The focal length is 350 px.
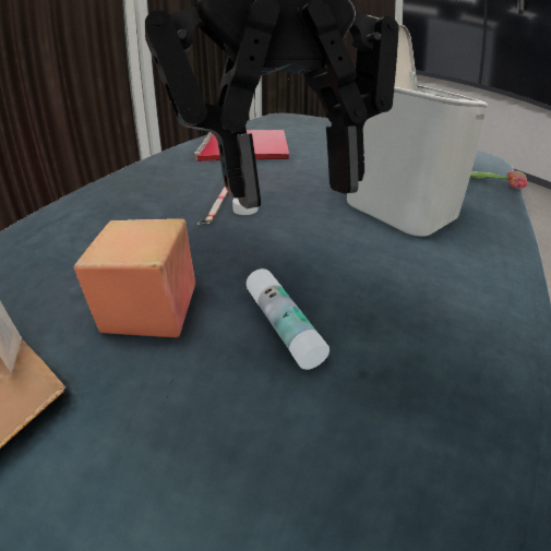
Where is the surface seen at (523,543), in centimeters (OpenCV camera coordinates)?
(14.5, 14.6, 12.1)

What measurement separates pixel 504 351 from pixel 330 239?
0.690 ft

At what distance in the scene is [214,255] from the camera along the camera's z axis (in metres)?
0.345

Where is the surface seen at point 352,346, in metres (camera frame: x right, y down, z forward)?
(0.057, 0.051, 0.250)

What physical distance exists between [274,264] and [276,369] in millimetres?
126

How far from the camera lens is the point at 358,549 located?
0.134 meters

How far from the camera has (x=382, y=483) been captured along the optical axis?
0.539 feet

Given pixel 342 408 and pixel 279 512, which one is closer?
pixel 279 512

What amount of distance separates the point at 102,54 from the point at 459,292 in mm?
781

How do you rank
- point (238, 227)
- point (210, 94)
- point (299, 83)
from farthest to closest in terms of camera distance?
point (299, 83) > point (210, 94) > point (238, 227)

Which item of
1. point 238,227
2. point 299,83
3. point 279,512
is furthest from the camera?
point 299,83

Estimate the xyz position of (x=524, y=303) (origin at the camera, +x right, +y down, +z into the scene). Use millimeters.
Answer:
(250, 24, 290)

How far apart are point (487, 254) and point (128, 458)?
1.331ft

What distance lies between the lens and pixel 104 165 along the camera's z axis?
2.301ft

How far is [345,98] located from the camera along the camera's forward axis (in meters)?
0.164

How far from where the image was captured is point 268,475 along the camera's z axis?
6.69 inches

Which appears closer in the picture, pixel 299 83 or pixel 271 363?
pixel 271 363

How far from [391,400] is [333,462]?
5.9 cm

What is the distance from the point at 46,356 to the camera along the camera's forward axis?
9.07 inches

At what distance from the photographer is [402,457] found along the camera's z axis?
0.580 feet

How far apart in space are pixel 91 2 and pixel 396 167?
27.11 inches

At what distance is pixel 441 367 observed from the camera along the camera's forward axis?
9.13 inches

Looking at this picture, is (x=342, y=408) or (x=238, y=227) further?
(x=238, y=227)
